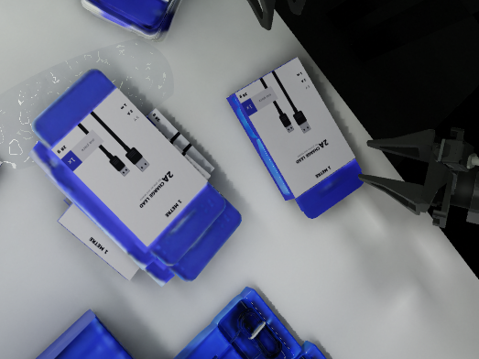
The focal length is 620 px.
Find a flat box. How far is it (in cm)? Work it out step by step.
Pixel: (123, 185)
Endpoints: (53, 101), (193, 244)
Span in the image = sqrt((193 - 53)**2 + (244 - 101)**2) = 200 px
True span ~ 22.4 cm
Distance from the camera = focal length * true span / span in the image = 620 * 22.4 / 200 = 69.4 cm
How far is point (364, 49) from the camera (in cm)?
139.3
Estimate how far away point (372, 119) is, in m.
1.408
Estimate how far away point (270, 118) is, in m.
0.773
